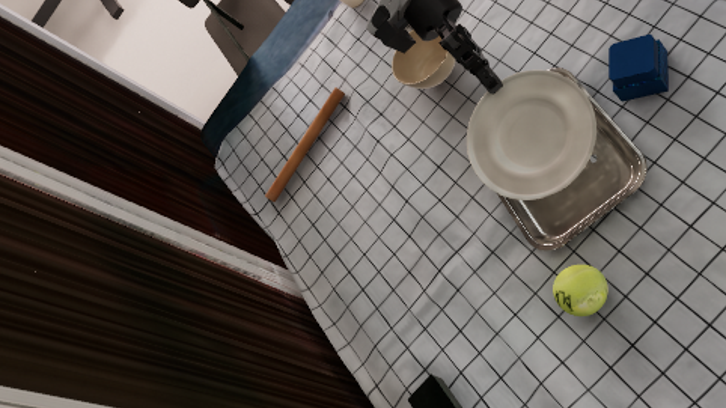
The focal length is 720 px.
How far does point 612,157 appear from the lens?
977mm

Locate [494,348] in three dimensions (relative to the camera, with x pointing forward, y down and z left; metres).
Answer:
(0.982, 0.197, -0.180)

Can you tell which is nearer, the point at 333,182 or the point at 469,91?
the point at 469,91

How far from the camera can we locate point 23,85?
1638mm

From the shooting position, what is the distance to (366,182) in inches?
49.78

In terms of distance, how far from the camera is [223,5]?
7.314 feet

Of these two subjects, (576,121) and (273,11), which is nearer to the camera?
(576,121)

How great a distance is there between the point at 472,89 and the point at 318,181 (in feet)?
1.116

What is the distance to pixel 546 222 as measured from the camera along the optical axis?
3.297 feet

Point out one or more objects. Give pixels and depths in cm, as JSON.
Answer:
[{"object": "white plate", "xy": [538, 112], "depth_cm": 100.0}, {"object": "black board eraser", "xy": [430, 407], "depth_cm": 97.6}, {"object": "blue block", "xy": [639, 71], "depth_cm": 94.1}, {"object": "yellow green tennis ball", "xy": [583, 294], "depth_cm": 87.5}, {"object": "brown wooden stick", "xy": [312, 134], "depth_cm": 137.7}]

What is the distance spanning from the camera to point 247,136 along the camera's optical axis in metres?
1.537

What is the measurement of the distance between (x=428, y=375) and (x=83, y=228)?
541 mm

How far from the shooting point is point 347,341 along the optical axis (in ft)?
3.803

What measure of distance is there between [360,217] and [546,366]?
1.439 feet

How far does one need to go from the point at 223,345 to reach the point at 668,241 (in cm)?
60.1

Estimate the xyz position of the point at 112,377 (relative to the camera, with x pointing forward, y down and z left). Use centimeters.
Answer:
(75.8, 18.2, 26.4)

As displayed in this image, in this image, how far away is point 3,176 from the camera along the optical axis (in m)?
1.010

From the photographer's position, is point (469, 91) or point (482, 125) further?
point (469, 91)
